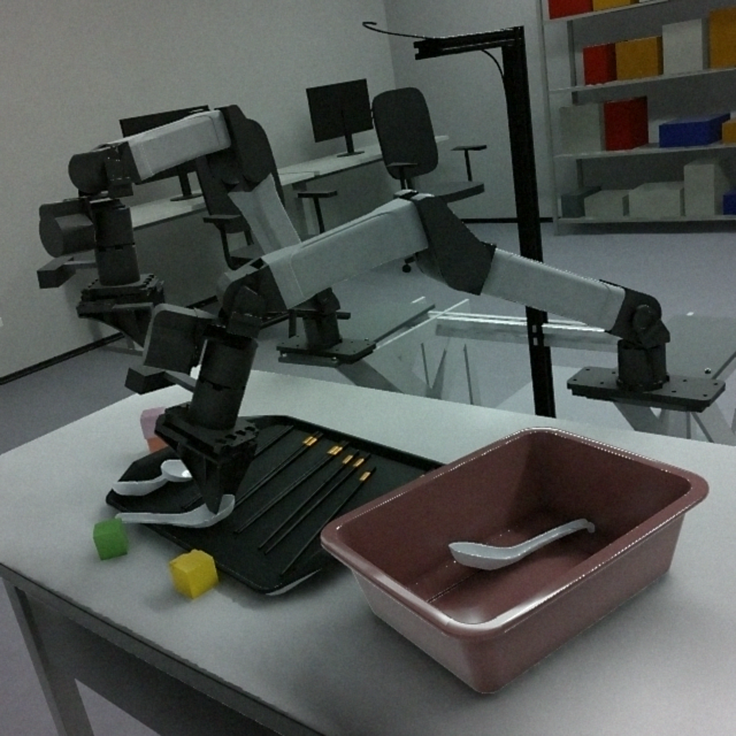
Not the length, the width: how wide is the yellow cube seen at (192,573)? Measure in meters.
0.049 metres
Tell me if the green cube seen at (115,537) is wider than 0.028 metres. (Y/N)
Y
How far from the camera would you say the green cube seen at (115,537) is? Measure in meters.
0.928 metres
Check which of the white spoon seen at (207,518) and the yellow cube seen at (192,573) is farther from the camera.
the white spoon
